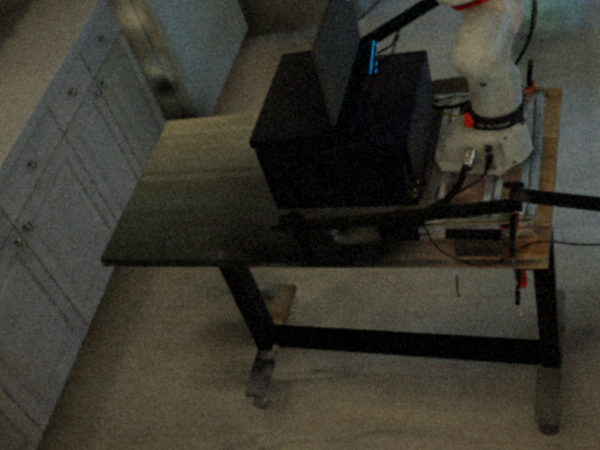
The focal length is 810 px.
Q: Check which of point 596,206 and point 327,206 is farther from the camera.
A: Point 327,206
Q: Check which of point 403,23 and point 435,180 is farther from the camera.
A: Point 403,23
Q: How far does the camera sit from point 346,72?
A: 2.00 m
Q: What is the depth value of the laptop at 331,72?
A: 1.88 m
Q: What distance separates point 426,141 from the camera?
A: 2.11 m
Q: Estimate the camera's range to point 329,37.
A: 1.87 m
